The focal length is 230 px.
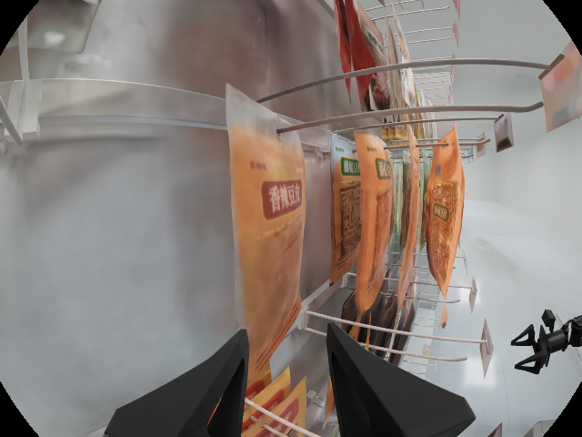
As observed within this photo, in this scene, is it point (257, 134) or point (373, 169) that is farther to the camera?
point (373, 169)

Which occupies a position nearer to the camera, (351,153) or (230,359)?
(230,359)

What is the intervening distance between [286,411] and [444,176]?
37.7cm

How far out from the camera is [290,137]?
0.22 meters

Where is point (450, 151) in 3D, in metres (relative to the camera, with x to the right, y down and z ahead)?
(0.218, -0.091, 0.252)

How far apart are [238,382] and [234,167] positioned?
110 millimetres

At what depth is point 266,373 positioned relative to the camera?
0.24 metres

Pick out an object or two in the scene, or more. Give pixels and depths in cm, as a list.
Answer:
- orange packet [447,182]: 26.4 cm

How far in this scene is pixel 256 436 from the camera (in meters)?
0.16

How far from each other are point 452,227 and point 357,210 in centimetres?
15.9

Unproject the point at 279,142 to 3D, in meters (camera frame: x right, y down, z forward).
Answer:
(-0.010, -0.066, 0.193)

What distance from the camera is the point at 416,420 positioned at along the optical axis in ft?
0.10

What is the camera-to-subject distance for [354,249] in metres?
0.37

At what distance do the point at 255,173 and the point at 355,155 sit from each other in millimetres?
253

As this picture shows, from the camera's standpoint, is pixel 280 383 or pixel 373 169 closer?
pixel 280 383

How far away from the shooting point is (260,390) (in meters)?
0.23

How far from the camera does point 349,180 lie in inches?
13.10

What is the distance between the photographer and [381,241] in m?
0.31
